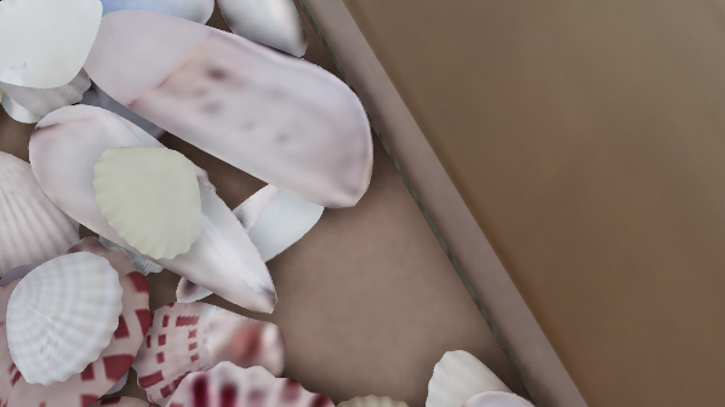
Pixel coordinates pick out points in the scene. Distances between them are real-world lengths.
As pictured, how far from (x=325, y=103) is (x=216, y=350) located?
52mm

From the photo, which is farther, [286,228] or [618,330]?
[286,228]

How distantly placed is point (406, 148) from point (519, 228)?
0.046 m

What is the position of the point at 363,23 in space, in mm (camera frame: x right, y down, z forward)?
(0, -32, 453)

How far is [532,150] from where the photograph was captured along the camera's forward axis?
0.427m

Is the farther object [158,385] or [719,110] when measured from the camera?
[158,385]

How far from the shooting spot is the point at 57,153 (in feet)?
1.576

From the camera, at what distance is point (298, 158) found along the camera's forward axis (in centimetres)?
48.3

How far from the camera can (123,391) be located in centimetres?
47.4

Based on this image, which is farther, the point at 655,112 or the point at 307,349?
the point at 307,349

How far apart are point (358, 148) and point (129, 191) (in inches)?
1.73

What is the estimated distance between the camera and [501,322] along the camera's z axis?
0.473 metres

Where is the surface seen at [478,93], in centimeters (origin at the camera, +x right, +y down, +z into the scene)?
(2.0, -1.9, 43.4)

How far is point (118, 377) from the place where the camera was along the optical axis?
1.536ft

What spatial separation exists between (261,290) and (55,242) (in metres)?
0.041

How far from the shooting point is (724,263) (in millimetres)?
399

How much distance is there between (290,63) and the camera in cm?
48.5
